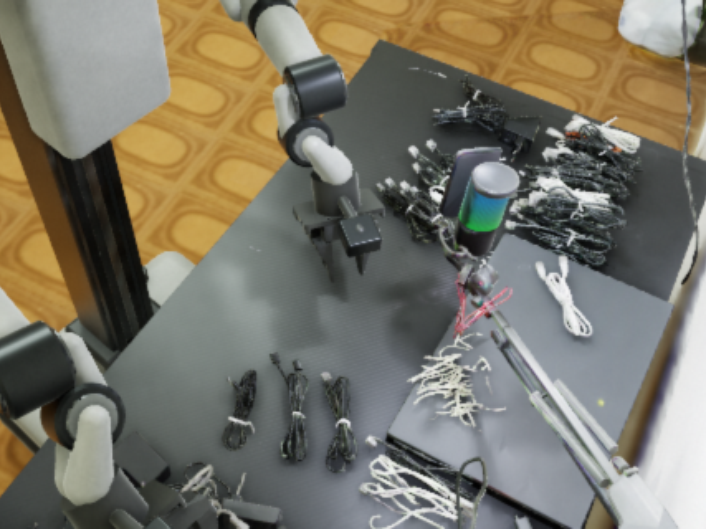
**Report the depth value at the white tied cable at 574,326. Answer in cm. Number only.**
114.4

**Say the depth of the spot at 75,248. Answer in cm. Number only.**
139.1

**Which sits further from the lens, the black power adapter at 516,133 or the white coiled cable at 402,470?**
black power adapter

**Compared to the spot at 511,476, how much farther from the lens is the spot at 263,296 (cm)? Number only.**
16.4

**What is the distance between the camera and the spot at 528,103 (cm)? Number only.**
144.7

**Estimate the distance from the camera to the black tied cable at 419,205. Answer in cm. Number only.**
128.7

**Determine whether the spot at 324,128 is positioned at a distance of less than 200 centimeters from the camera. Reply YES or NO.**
YES.

